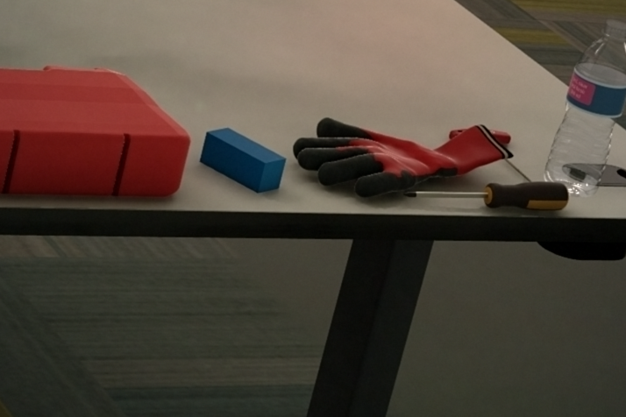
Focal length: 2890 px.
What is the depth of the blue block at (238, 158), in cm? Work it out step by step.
Physical size ~ 9.2 cm
Endpoints: (204, 140), (280, 180)
Size in the image = sqrt((280 - 204)**2 + (180 - 140)**2) = 86 px
Depth = focal length * physical size / size in the image = 2890 * 9.2 / 86 = 309.2 cm
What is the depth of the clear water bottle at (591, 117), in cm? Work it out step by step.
Physical size ~ 5.6 cm
Endpoints: (565, 109), (614, 124)
Size in the image = sqrt((614 - 565)**2 + (124 - 109)**2) = 51 px
Depth = focal length * physical size / size in the image = 2890 * 5.6 / 51 = 317.3 cm
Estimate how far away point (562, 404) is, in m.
4.538
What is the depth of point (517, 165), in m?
3.267
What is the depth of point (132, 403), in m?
4.180
